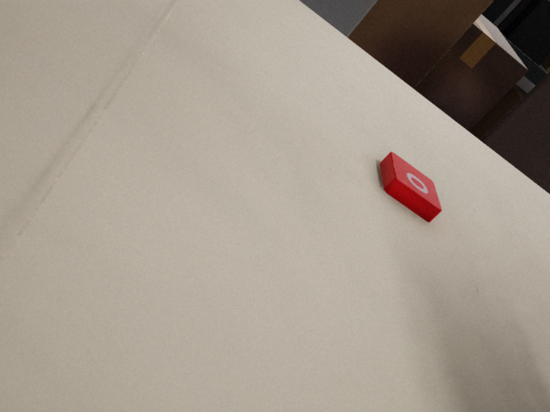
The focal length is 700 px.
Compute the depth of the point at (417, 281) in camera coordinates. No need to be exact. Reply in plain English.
Depth: 0.30 m.
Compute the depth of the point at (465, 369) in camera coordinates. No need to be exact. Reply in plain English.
Depth: 0.27 m.
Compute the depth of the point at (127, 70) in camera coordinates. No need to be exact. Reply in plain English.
Depth: 0.27 m.
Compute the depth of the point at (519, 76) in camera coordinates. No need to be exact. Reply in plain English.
Depth: 1.89 m.
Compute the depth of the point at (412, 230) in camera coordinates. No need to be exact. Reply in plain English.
Depth: 0.34 m.
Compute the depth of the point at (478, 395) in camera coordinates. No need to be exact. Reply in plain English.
Depth: 0.26 m.
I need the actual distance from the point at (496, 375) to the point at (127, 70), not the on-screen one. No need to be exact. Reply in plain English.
Around 0.19 m.
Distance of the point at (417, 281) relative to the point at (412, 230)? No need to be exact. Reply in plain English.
They're about 0.04 m apart.
